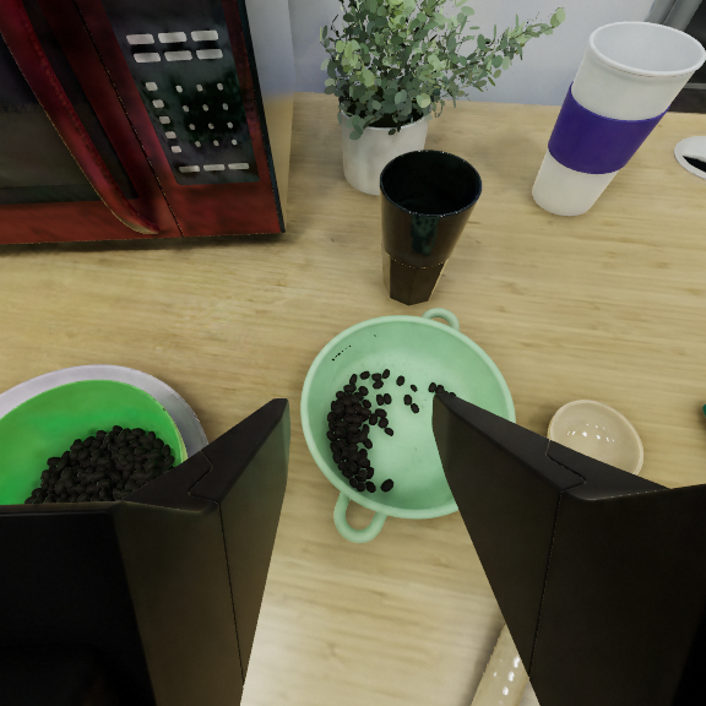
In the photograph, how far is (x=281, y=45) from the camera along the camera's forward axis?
1.424 ft

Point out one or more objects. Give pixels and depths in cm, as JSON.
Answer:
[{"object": "white cup", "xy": [641, 71], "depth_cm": 32.7}, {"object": "green plant", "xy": [386, 109], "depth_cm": 37.1}, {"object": "mint-green container", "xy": [427, 484], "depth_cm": 33.1}, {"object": "black cup", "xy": [418, 190], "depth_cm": 35.8}, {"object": "green bowl", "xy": [92, 402], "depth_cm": 31.2}]

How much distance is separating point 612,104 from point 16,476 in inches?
22.36

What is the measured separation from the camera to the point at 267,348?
0.390 metres

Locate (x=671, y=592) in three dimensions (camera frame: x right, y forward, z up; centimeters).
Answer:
(3.2, 4.5, -2.4)

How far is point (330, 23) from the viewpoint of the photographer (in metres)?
0.556

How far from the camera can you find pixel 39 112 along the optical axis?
0.298m

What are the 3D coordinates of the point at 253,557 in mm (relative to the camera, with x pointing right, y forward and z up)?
(-18, 74, -36)

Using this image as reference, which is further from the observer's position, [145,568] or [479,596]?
[479,596]

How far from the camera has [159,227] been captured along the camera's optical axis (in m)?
0.406

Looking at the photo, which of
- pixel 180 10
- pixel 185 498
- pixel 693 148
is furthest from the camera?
pixel 693 148

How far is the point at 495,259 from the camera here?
1.457 ft

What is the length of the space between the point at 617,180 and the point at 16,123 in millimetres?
619

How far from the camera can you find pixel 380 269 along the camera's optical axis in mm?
437

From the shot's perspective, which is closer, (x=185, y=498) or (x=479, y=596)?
(x=185, y=498)

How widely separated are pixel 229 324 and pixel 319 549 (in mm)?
220

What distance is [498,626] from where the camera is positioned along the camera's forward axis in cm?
29.4

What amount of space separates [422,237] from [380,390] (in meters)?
0.136
